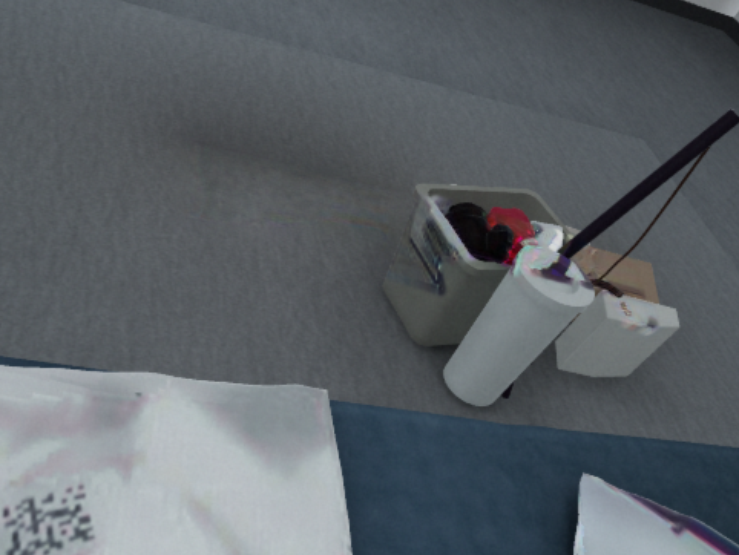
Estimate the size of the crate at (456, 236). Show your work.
Physical span ≈ 41.7 cm
Edges: (411, 210), (548, 344)
Apparent span = √((548 - 411)² + (344 - 210)²) = 192 px
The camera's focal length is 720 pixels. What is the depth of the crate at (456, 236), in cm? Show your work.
Depth = focal length · physical span / apparent span = 720 · 41.7 / 192 = 156.4 cm
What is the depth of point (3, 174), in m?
1.589
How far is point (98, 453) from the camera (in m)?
0.319
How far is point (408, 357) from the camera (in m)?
1.612
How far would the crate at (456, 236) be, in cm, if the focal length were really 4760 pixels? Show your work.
Depth = focal length · physical span / apparent span = 4760 · 41.7 / 192 = 1033.8 cm
